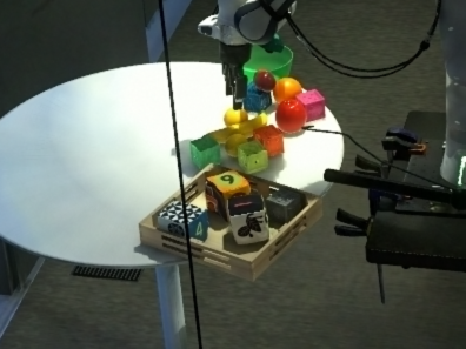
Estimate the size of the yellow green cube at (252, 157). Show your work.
Real span ≈ 7.1 cm
Edges: (248, 142), (257, 171)
Span in pixels = √((257 − 248)² + (171 − 142)²) = 30 px
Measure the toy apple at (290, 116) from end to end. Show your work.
Real span ≈ 8.1 cm
Edges: (290, 99), (290, 132)
Span in pixels = 132 − 99 = 33 px
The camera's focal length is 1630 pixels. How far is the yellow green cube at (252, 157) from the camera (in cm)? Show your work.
Distance = focal length × real span / span in pixels = 1630 × 7.1 / 30 = 385.8 cm
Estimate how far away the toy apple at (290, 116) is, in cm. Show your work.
Distance = focal length × real span / span in pixels = 1630 × 8.1 / 33 = 400.1 cm
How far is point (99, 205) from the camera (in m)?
3.772
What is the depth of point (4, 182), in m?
3.906
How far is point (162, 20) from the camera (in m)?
2.852
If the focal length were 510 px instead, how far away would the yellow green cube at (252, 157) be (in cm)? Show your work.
Distance = focal length × real span / span in pixels = 510 × 7.1 / 30 = 120.7 cm
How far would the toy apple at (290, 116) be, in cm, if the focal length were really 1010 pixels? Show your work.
Distance = focal length × real span / span in pixels = 1010 × 8.1 / 33 = 247.9 cm
